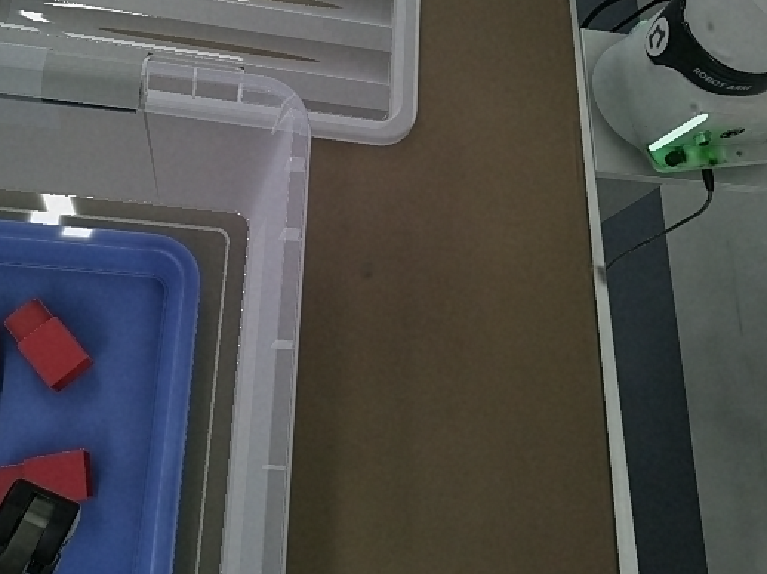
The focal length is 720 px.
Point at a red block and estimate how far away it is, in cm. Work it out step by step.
Pixel: (40, 346)
Edge pixels: (19, 309), (74, 378)
Apparent size = √((74 - 19)² + (378 - 309)²) = 88 px
True size ≈ 6.4 cm
Depth = focal length · true size / apparent size = 720 · 6.4 / 88 = 52.4 cm
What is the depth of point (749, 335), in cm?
125.2
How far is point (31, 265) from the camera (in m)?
0.54
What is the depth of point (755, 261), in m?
1.26
